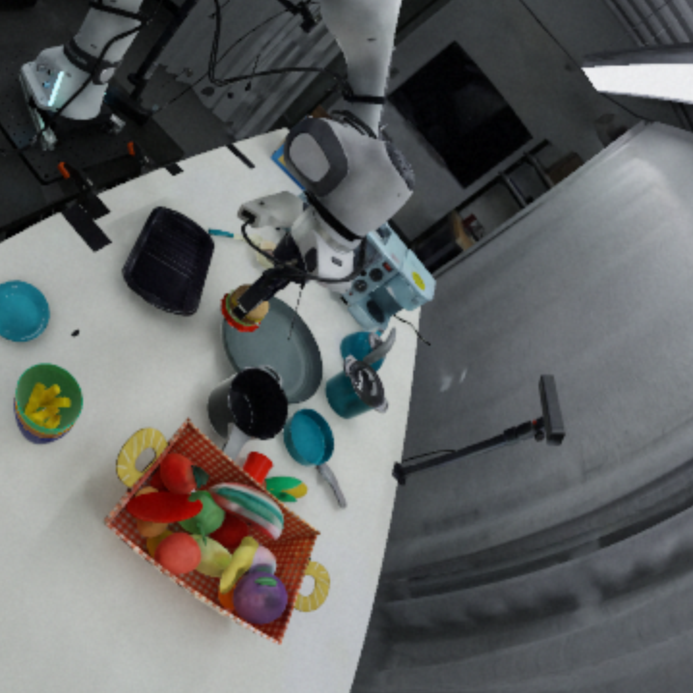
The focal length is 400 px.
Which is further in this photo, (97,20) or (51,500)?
(97,20)

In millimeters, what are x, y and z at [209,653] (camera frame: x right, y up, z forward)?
(-173, -431, 412)

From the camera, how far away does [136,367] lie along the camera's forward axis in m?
0.551

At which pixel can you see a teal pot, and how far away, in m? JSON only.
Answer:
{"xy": [338, 396], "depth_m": 0.840}

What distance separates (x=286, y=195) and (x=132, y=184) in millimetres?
398

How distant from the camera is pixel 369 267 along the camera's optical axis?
100.9 cm

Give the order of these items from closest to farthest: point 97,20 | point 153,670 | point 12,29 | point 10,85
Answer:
point 153,670, point 97,20, point 10,85, point 12,29

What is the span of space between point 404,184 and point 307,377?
0.491 metres

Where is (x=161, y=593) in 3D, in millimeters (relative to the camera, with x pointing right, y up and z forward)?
(-232, -335, 415)

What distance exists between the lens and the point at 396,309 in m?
1.164

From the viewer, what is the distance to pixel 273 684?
1.460ft

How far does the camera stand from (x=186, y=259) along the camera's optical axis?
0.728m

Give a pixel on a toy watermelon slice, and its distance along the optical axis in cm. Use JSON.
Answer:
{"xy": [269, 522], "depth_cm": 48.2}

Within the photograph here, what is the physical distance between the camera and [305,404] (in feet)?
2.654

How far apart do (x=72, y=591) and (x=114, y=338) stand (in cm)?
37.8

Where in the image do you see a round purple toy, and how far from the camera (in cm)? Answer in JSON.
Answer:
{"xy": [261, 593], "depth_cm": 41.2}

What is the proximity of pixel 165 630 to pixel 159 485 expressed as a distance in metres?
0.207

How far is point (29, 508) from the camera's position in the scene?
34.0 cm

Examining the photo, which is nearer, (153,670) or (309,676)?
(153,670)

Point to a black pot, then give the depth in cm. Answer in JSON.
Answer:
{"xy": [251, 402], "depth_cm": 68.4}

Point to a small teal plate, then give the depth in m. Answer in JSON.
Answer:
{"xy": [12, 321], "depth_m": 0.409}

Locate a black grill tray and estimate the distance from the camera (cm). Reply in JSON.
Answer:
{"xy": [159, 257], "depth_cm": 67.5}

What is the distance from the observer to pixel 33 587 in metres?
0.296
